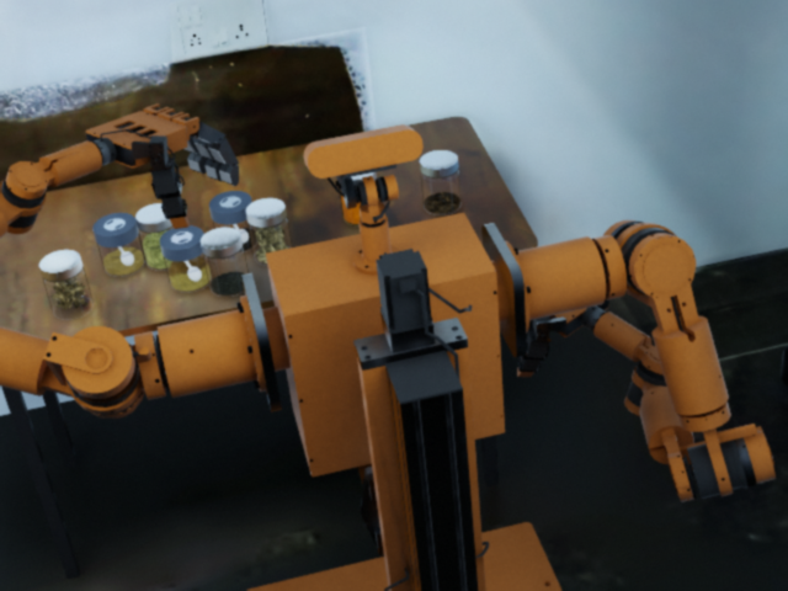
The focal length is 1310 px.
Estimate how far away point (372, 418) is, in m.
1.703
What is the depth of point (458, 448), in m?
1.659
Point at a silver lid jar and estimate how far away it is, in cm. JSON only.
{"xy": [67, 302], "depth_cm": 255.8}
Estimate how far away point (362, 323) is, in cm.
177.4
